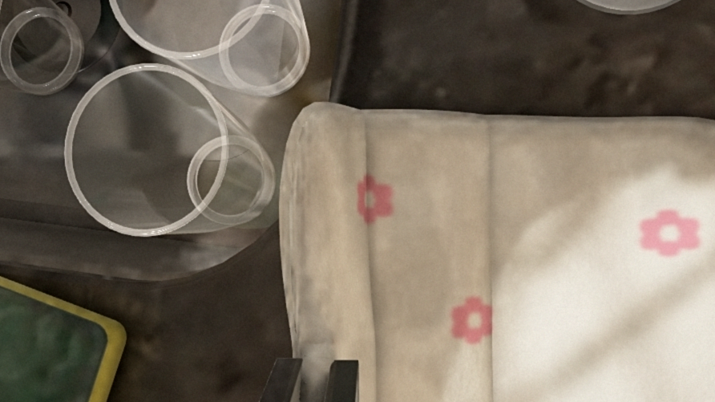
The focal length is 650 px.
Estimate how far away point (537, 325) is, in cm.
23.3
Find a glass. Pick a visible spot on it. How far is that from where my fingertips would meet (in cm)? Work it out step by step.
Where the fingertips would meet: pixel (319, 397), depth ≈ 16.2 cm
Glass: pixel (128, 139), depth ≈ 35.3 cm
Forward = object depth − fingertip depth = 35.3 − 16.2 = 19.1 cm
Right of the fingertips ≈ -11.6 cm
Down from the fingertips ≈ -9.3 cm
Straight-line distance = √(forward² + right² + down²) = √(19.1² + (-11.6)² + (-9.3)²) = 24.2 cm
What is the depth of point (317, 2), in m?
0.411
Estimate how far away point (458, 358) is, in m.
0.227
